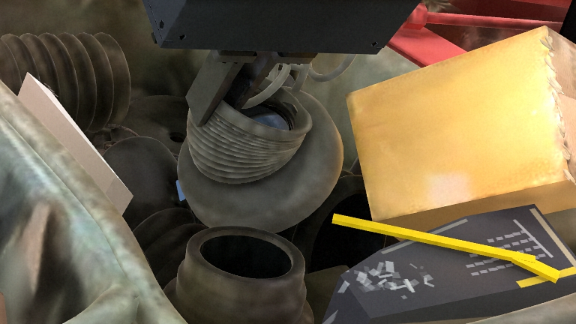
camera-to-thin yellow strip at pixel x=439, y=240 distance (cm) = 71
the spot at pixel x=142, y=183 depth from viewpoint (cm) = 79
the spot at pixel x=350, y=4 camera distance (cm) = 64
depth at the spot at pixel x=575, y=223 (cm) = 81
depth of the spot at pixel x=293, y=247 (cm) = 69
